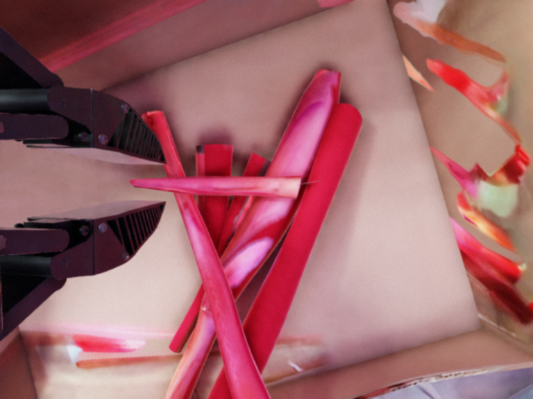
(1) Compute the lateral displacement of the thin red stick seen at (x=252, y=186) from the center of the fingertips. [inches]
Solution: 2.5 inches to the right or so.
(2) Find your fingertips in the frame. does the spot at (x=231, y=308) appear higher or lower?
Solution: In the frame, the spot at (x=231, y=308) appears lower than the fingertips.
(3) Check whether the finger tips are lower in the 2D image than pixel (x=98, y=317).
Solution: No.
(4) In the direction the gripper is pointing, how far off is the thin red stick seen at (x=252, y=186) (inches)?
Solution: About 0.2 inches along the axis.
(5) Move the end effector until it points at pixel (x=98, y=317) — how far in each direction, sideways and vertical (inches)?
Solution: Shift 2.0 inches to the left and 3.7 inches down.
